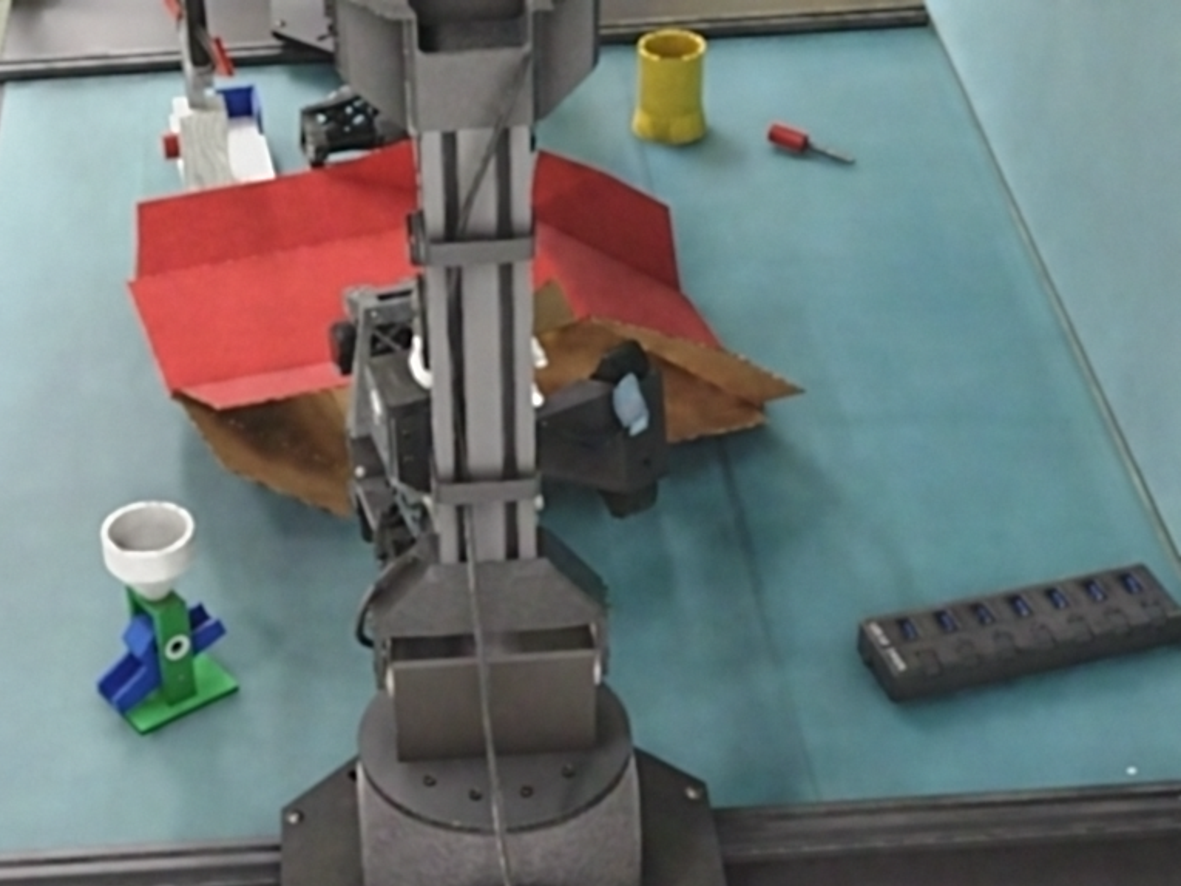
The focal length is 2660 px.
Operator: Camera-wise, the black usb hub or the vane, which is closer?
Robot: The black usb hub
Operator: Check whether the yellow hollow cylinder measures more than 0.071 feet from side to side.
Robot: Yep
